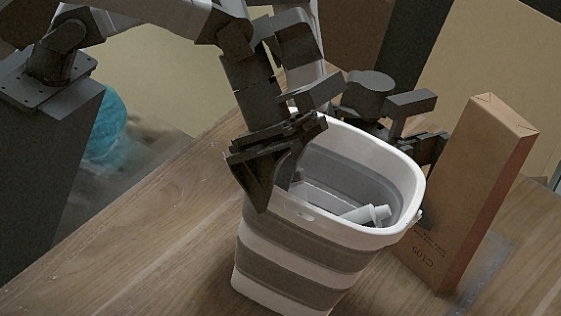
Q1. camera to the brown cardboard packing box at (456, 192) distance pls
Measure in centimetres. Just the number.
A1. 272

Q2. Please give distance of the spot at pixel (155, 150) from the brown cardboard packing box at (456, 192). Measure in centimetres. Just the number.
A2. 181

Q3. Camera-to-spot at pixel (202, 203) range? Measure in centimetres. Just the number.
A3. 276

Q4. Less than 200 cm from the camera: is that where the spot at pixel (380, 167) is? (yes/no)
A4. No

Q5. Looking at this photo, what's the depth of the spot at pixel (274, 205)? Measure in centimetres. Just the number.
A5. 249

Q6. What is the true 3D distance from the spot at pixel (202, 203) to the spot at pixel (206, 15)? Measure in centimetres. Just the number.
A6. 48

